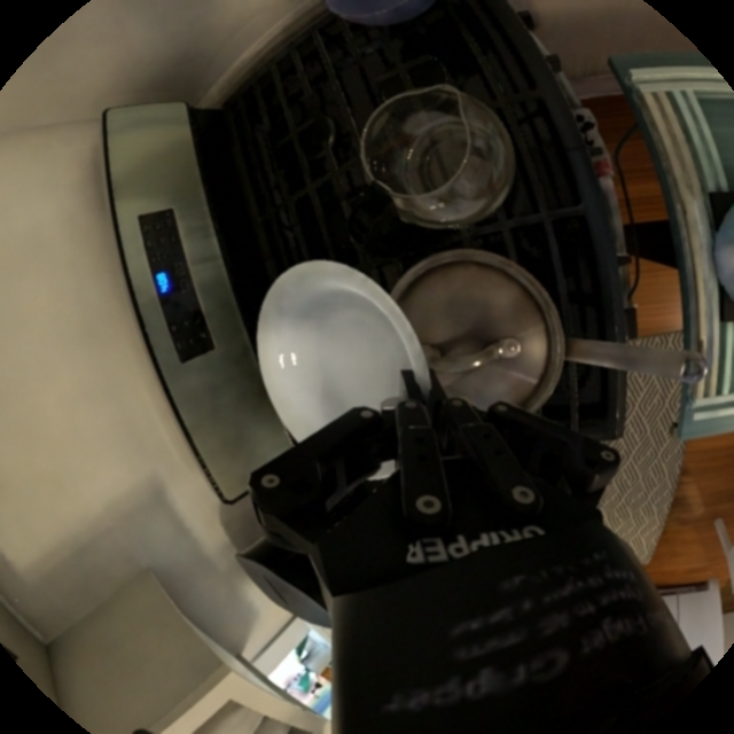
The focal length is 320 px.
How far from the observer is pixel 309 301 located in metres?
0.200

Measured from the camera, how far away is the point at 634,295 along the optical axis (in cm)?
89.7

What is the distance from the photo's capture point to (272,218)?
492 mm

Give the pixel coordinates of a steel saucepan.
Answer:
(600, 354)

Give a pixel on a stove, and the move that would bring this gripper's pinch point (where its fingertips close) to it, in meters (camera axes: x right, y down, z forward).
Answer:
[594, 201], offset (0.223, -0.192, 0.079)

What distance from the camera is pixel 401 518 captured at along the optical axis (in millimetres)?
74

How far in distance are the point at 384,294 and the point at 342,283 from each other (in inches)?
1.33

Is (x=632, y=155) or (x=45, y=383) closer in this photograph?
(x=45, y=383)

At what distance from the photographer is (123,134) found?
319mm

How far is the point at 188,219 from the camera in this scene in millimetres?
430

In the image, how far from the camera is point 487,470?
0.082 m

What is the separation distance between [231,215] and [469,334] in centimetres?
49.2

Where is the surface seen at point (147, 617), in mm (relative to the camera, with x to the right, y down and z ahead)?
(-347, 396, 301)

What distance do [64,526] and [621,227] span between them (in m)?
1.027

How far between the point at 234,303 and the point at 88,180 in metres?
0.423

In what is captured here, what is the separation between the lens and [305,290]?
18.7 cm

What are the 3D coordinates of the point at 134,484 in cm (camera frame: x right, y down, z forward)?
(-42.5, 21.5, 44.2)

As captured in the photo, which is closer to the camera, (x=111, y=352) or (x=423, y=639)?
(x=423, y=639)

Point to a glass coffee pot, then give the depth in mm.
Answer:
[469, 166], 205 mm

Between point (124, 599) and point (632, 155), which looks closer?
point (124, 599)
